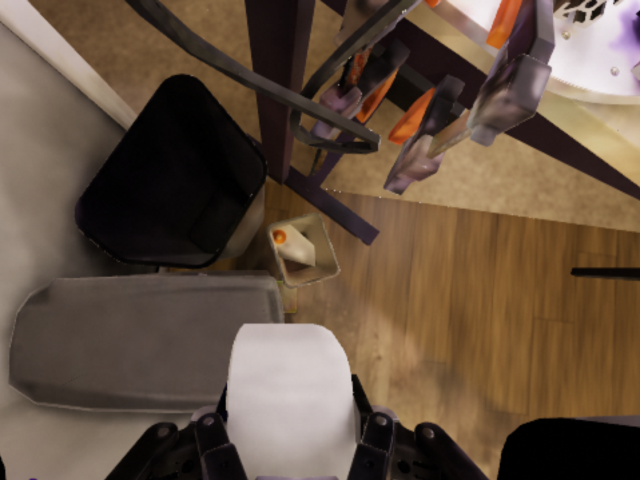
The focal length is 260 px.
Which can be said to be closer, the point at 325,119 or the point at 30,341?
the point at 325,119

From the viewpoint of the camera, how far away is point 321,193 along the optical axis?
99.9 centimetres

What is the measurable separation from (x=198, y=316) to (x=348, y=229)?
0.69 m

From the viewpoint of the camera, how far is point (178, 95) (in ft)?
1.80

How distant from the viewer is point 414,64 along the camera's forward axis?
25.3 cm

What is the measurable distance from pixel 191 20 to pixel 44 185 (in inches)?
42.77

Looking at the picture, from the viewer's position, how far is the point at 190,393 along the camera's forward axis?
1.326 ft

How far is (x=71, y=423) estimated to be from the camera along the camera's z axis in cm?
36.5

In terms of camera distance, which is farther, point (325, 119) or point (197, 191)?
point (197, 191)

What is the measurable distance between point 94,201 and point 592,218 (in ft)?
6.09

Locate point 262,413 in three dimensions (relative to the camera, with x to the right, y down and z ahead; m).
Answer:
(-0.031, 0.085, 0.123)

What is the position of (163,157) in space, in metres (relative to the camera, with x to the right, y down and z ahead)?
(-0.416, -0.215, 0.617)

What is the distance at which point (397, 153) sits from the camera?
3.898 feet

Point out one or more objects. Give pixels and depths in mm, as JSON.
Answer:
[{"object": "white carton", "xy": [299, 250], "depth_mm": 821}, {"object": "black waste bin", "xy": [136, 214], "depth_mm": 636}]

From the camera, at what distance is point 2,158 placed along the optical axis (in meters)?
0.33

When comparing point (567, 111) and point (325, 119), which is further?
point (567, 111)

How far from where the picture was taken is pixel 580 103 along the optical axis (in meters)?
0.21

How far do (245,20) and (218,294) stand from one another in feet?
4.19
